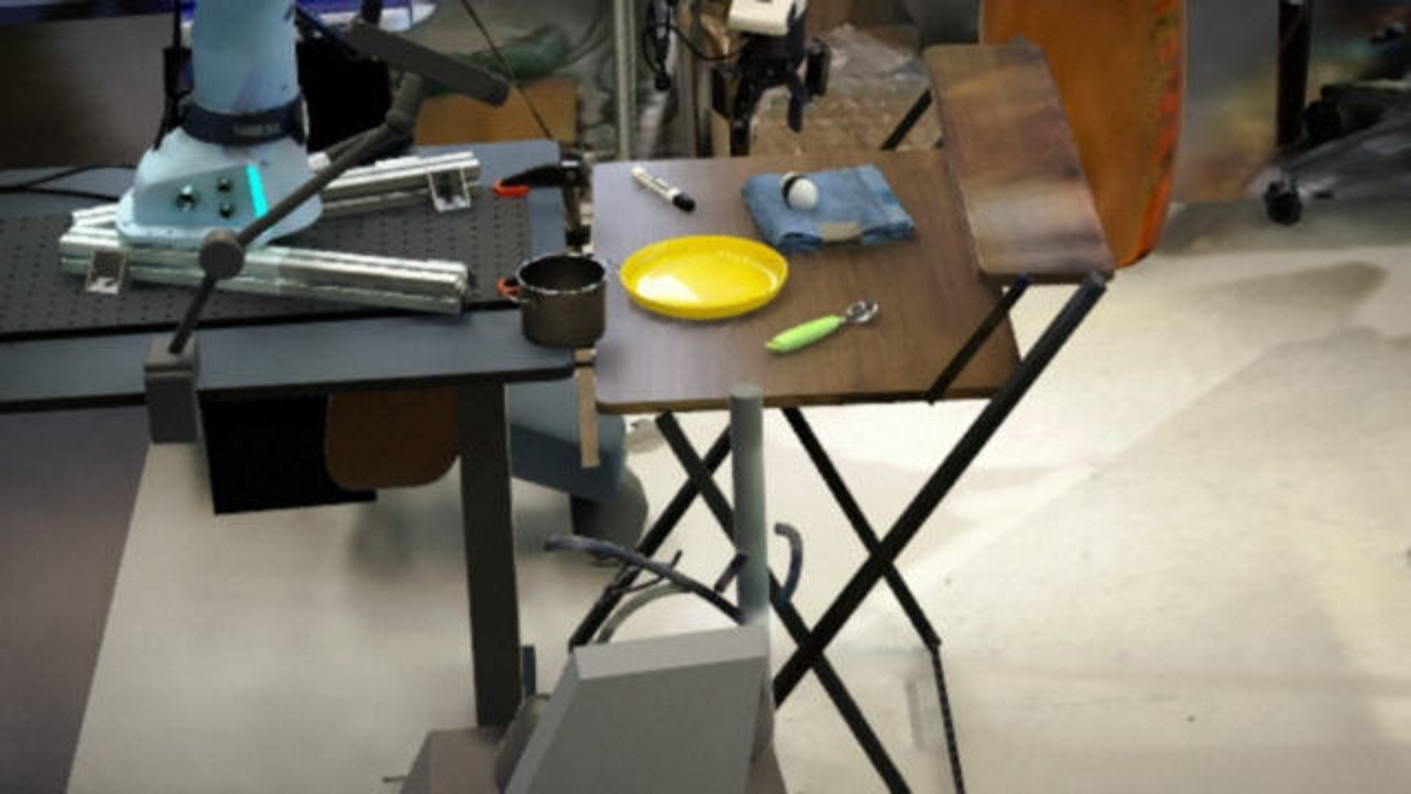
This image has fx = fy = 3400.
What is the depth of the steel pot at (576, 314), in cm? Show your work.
Real size ~ 9.2 cm
Opposite edges: (520, 301), (606, 301)
Size in pixels = 606 - 520 = 86 px
Distance from the camera = focal length * real size / size in pixels = 3400 * 9.2 / 86 = 363.7 cm
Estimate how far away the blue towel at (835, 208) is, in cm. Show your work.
Real size ~ 17.0 cm
Opposite edges: (751, 216), (899, 203)
Size in pixels = sqrt((899 - 751)**2 + (216 - 203)**2) = 149 px
Distance from the camera = focal length * real size / size in pixels = 3400 * 17.0 / 149 = 387.9 cm
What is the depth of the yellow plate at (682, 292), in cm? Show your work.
Real size ~ 17.9 cm
Opposite edges: (621, 277), (784, 277)
Size in pixels = 784 - 621 = 163 px
Distance from the camera = focal length * real size / size in pixels = 3400 * 17.9 / 163 = 373.4 cm
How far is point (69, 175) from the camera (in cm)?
385.1
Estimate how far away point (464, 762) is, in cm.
266.4
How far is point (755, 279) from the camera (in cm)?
375.6
